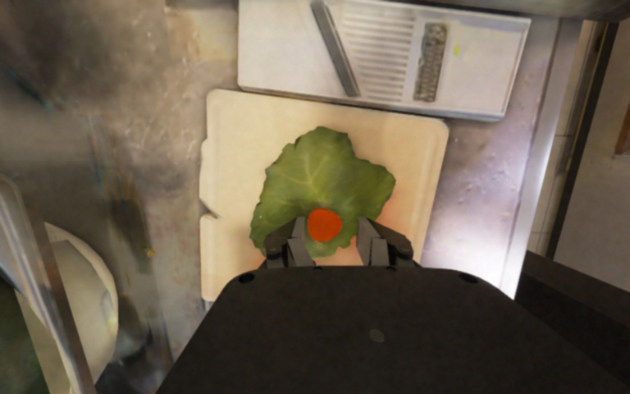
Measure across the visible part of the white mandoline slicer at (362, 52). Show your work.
Real size: about 22.0 cm
Edge pixels: (237, 37), (516, 71)
Size in the image = sqrt((516 - 237)^2 + (71 - 37)^2) = 281 px
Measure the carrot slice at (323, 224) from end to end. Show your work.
Real size: about 3.1 cm
Edge pixels: (307, 224), (342, 224)
Size in the image = 342 - 307 = 35 px
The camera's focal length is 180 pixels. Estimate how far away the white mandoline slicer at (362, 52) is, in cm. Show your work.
Depth = focal length * real size / size in the image = 180 * 22.0 / 281 = 14.1 cm
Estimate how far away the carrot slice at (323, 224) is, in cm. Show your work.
Depth = focal length * real size / size in the image = 180 * 3.1 / 35 = 15.9 cm
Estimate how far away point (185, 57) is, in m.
0.153
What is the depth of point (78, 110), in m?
0.160
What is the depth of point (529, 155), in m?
0.168
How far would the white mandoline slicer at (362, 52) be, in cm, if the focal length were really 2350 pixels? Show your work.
Depth = focal length * real size / size in the image = 2350 * 22.0 / 281 = 184.0 cm
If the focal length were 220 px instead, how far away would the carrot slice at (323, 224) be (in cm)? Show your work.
Depth = focal length * real size / size in the image = 220 * 3.1 / 35 = 19.5 cm
